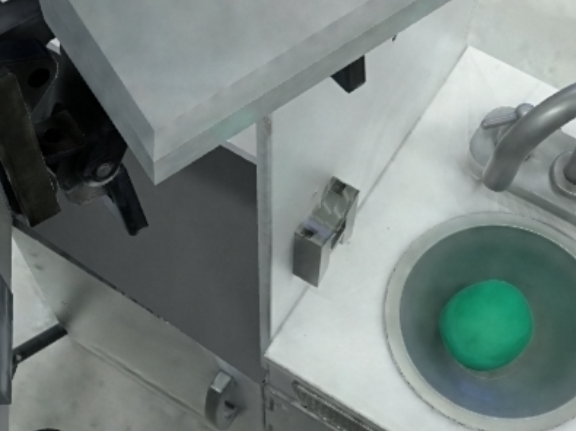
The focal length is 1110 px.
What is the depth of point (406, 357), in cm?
76.8
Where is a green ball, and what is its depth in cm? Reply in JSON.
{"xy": [484, 335], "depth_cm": 78.2}
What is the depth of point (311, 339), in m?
0.781
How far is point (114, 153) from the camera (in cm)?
31.0
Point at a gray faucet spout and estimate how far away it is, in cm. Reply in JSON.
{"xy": [530, 130], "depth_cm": 67.0}
